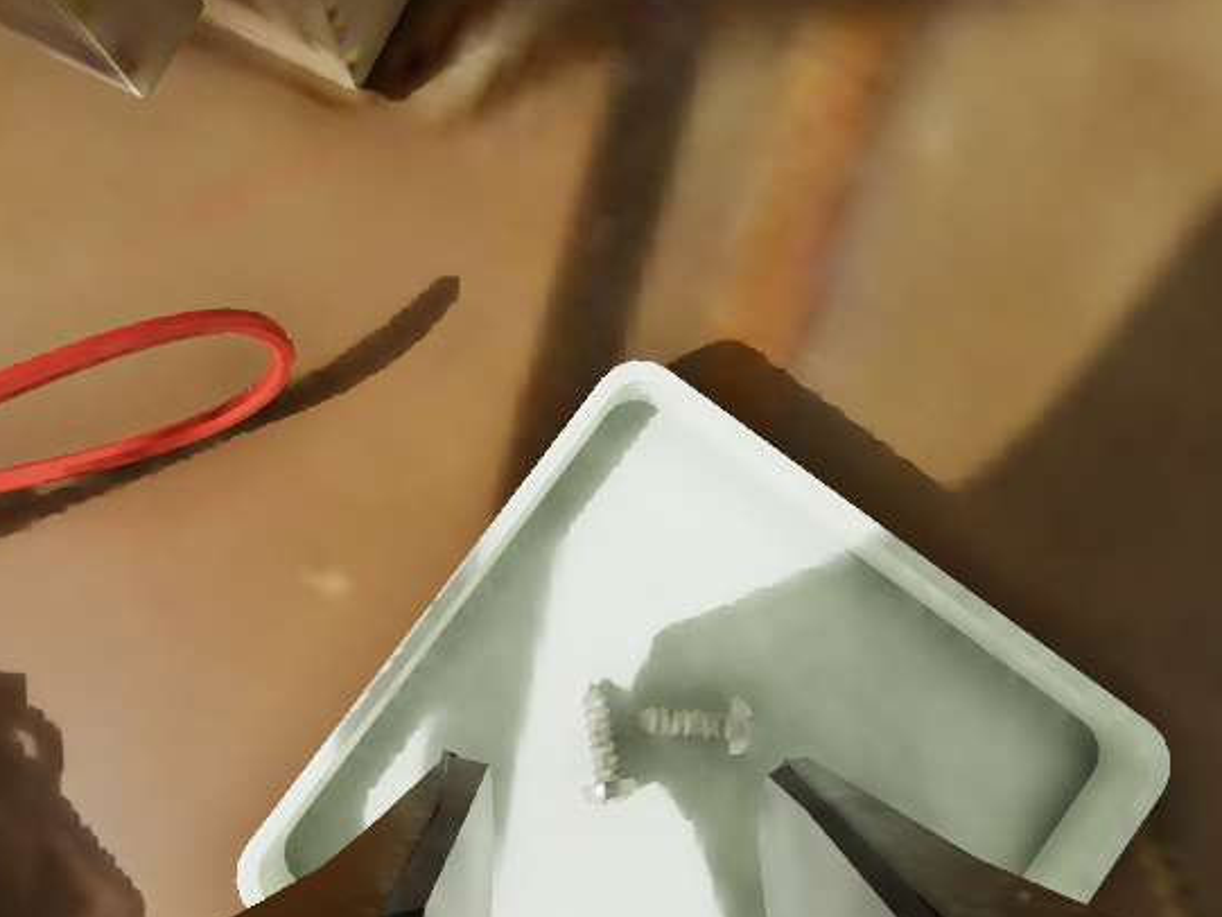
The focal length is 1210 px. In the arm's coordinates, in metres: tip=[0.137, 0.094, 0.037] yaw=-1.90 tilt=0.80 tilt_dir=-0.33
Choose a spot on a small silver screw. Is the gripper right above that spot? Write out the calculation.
Small silver screw: at (599, 723)
Where the gripper would land: (609, 722)
Gap right in the image ≈ -0.001 m
Gap up in the image ≈ 0.000 m
Image right, in the arm's axes = (cos(yaw), sin(yaw)) = (cos(-1.90), sin(-1.90)) = (-0.323, -0.946)
Image up, in the arm's axes = (-sin(yaw), cos(yaw)) = (0.946, -0.323)
Move = gap right × image right + gap up × image up = -0.001 × (-0.323, -0.946) + 0.000 × (0.946, -0.323) = (0.000, 0.001) m
Goal = tip + move = (0.137, 0.094) + (0.000, 0.001) = (0.137, 0.095) m
Distance to move = √(0.000² + 0.001²) = 0.001 m
Lined up (within 0.02 m)? 0.001 < 0.02, so yes
